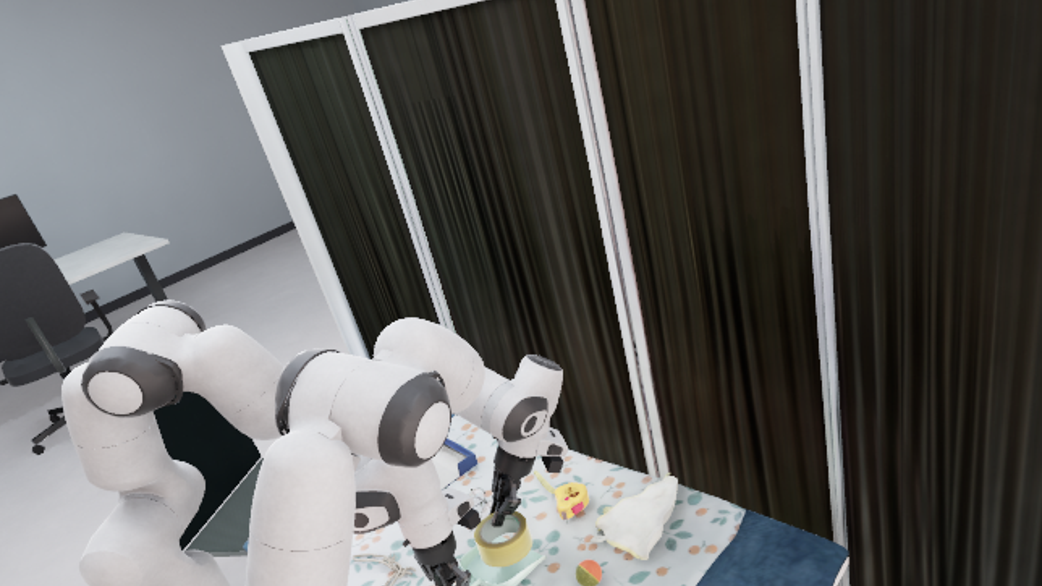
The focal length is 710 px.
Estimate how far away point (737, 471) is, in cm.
174.6
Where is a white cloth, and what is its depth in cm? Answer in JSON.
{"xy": [617, 522], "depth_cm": 139.6}
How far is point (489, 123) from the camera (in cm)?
155.6
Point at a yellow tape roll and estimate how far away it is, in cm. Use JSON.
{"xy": [494, 552], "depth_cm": 128.9}
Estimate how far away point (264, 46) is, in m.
1.81
